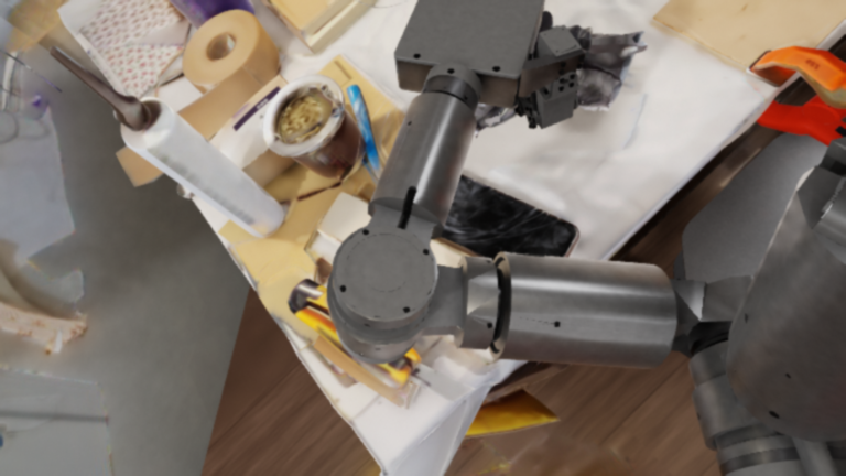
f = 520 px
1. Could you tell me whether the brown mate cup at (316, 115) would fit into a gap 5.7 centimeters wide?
No.
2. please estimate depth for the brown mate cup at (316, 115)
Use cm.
From the viewpoint of this photo, the brown mate cup at (316, 115) is 57 centimeters away.
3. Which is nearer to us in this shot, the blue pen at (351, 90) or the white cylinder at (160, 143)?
In this photo, of the blue pen at (351, 90) and the white cylinder at (160, 143), the one closer to the camera is the white cylinder.
